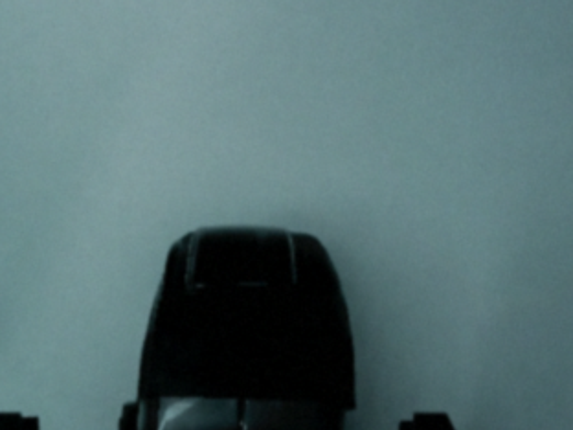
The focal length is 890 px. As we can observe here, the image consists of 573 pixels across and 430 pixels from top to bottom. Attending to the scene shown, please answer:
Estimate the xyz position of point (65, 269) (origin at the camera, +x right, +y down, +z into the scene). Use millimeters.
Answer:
(-63, 15, 250)

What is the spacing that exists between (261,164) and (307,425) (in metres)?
0.104

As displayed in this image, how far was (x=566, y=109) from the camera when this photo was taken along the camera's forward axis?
0.857ft

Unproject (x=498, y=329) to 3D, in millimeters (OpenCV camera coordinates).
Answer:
(60, 32, 254)

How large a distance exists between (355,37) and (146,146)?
6.9cm

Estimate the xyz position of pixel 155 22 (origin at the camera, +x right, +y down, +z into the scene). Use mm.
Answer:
(-38, -56, 259)

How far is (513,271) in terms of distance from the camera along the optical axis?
256mm

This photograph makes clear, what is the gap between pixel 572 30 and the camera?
0.264 m

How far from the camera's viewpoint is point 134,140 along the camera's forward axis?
255mm

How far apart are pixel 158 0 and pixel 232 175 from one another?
2.21 inches

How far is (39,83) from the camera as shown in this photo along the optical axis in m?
0.255

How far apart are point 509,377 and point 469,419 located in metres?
0.016

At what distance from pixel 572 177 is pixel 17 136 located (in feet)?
0.524

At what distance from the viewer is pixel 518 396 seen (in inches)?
9.94

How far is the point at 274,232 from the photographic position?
20.0 cm

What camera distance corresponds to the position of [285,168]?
0.840 feet

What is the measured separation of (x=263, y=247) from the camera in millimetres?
191

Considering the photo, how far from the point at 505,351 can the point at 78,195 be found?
12.9 centimetres
